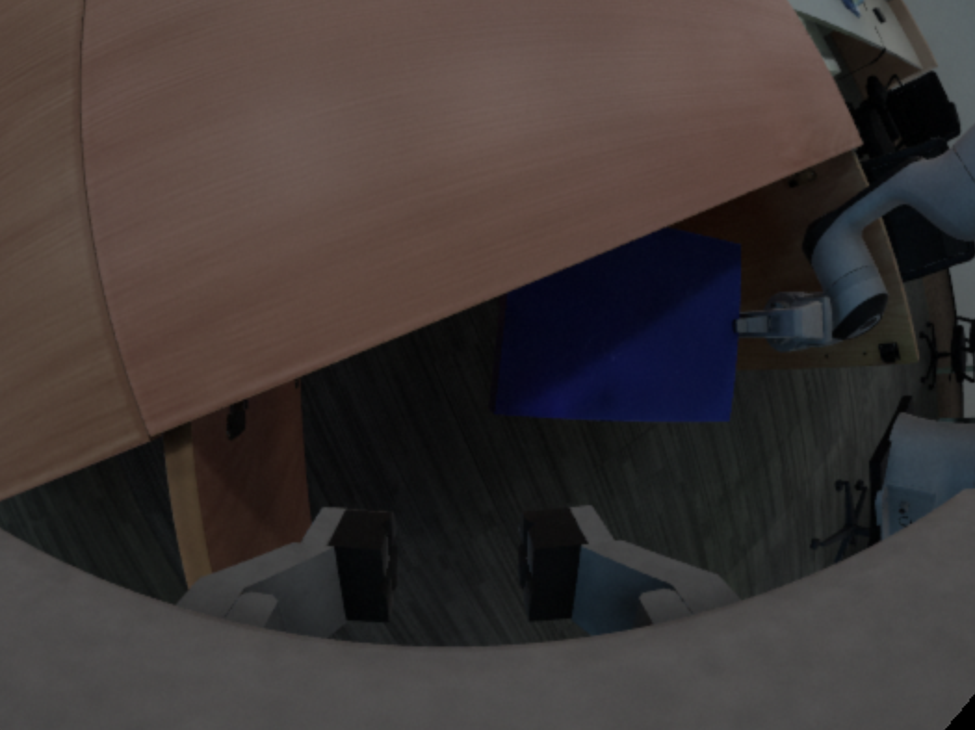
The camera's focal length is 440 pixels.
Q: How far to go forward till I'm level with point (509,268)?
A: 6.2 inches
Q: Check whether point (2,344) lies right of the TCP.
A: Nope
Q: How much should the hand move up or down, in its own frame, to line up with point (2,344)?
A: 1.0 inches up
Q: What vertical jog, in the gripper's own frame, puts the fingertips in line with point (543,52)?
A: 8.6 inches up
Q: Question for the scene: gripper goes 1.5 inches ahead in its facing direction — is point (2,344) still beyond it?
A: Yep
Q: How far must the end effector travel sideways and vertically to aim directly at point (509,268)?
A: 1.1 inches right; 2.5 inches up
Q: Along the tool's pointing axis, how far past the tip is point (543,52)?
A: 7.5 inches
